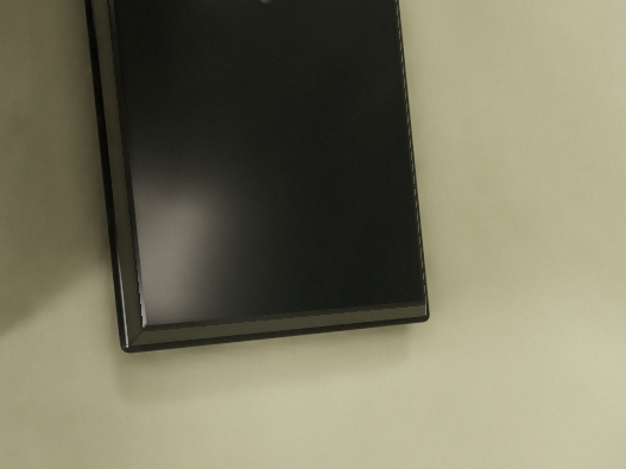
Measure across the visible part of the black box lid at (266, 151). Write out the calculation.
Real span ≈ 10.8 cm
Edge pixels: (102, 168), (412, 136)
Span in the image = sqrt((412 - 102)^2 + (168 - 136)^2) = 312 px
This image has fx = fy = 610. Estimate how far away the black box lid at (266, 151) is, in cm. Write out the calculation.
Depth = focal length * real span / span in the image = 610 * 10.8 / 312 = 21.1 cm
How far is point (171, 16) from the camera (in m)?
0.20
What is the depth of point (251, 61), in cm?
20.4
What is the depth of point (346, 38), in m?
0.22
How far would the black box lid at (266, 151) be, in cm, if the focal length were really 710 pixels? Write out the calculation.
Depth = focal length * real span / span in the image = 710 * 10.8 / 312 = 24.6 cm
